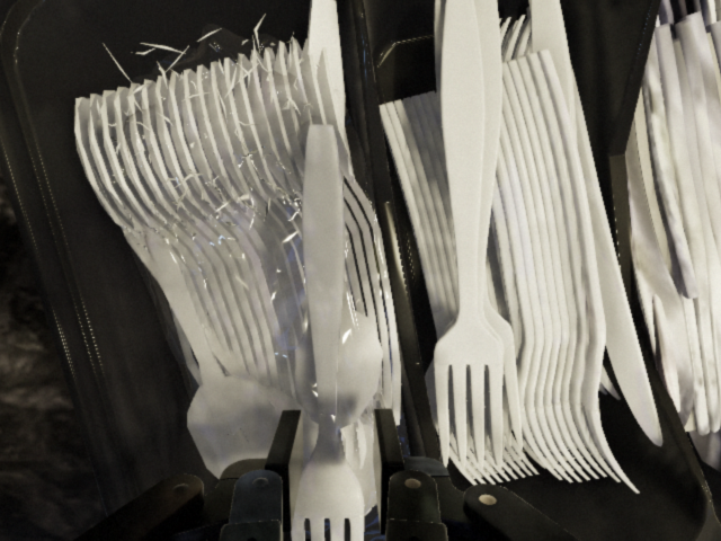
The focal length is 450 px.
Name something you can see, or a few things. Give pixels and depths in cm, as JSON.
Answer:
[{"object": "white forks", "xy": [557, 100], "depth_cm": 16.0}]

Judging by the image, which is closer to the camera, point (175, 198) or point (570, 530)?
point (175, 198)

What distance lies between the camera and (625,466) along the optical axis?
20.4 cm

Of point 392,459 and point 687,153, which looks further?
point 687,153

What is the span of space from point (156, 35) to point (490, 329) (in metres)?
0.164

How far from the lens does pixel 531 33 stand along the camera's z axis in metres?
0.178

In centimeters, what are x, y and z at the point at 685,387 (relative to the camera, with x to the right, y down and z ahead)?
(12.6, 4.5, 18.2)

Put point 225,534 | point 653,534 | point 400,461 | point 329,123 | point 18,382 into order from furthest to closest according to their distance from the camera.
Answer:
point 18,382 → point 653,534 → point 329,123 → point 400,461 → point 225,534

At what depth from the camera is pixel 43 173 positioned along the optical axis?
14.0 centimetres

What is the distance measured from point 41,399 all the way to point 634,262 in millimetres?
279

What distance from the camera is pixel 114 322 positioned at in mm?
159

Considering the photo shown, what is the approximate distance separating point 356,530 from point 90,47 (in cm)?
19.4

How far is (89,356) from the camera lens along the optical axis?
149 millimetres

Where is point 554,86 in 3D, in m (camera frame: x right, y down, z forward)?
(0.067, -0.064, 0.160)

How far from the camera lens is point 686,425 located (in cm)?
18.5

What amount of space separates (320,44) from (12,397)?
0.223 meters

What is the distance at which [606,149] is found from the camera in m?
0.179

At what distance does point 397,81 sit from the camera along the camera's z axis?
7.88 inches
